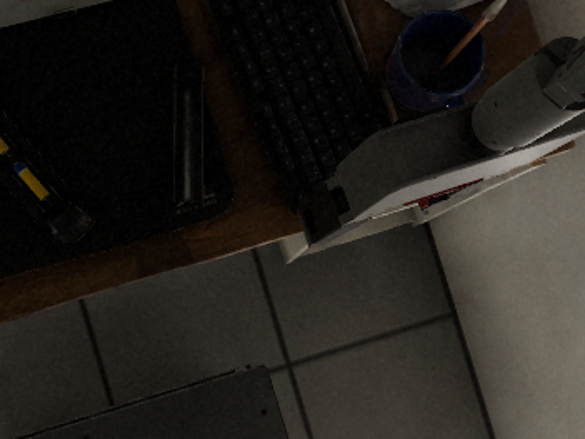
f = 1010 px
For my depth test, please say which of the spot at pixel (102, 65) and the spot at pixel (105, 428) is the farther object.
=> The spot at pixel (105, 428), I'd say.
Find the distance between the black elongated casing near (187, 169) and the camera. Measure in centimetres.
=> About 102.0 cm.
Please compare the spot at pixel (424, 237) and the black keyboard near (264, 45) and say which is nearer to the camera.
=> The black keyboard near (264, 45) is the nearer one.
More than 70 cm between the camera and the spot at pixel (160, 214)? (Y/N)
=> Y.
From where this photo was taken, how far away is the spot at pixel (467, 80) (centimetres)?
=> It's 103.3 cm away.
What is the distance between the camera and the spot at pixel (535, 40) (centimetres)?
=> I'd say 108.5 cm.
